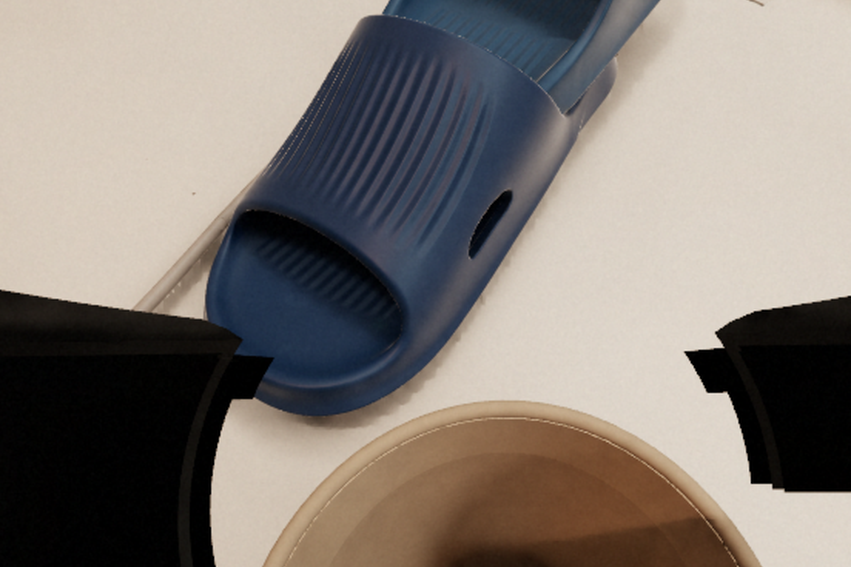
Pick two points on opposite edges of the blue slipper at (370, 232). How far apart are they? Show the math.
True size ≈ 14.9 cm
Opposite edges: (260, 400), (490, 51)
Apparent size = √((490 - 260)² + (400 - 51)²) = 418 px
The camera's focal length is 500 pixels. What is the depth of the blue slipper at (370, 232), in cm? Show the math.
Distance from the camera = focal length × true size / apparent size = 500 × 14.9 / 418 = 17.8 cm
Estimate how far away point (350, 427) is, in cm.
19.7
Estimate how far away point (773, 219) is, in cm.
24.7
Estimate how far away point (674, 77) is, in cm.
30.5
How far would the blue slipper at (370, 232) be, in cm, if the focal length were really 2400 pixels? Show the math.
Distance from the camera = focal length × true size / apparent size = 2400 × 14.9 / 418 = 85.6 cm
